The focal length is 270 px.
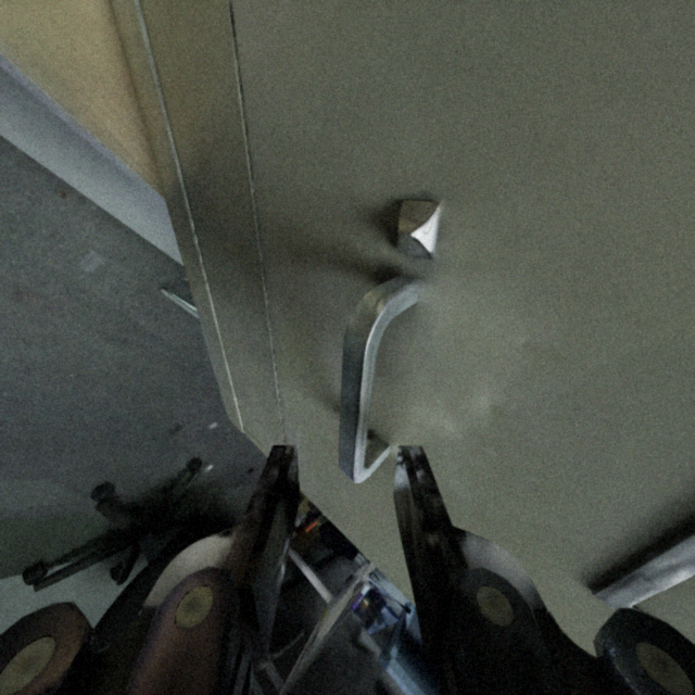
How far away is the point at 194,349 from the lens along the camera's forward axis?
3.933 ft

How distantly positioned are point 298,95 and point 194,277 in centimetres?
17.6

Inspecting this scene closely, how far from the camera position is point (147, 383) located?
3.613ft

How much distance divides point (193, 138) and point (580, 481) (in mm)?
235

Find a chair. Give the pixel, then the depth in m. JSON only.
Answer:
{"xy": [135, 535], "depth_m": 1.186}

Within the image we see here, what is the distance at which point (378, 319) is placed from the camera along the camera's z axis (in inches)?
3.02

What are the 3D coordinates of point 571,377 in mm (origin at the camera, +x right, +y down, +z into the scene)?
(62, 8, 73)

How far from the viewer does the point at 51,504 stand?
3.308 feet

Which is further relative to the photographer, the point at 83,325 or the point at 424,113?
the point at 83,325

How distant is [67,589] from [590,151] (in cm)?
205.1

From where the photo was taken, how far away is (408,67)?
7.0 cm

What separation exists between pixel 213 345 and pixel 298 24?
9.32 inches

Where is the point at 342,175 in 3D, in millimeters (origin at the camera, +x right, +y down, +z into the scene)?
(-2, -62, 95)

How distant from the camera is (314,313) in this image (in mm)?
136

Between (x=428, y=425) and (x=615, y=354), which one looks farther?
(x=428, y=425)

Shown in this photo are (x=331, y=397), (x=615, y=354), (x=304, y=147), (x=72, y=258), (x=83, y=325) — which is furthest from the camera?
(x=83, y=325)

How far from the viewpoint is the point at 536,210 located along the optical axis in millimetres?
64

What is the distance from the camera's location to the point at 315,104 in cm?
9.2
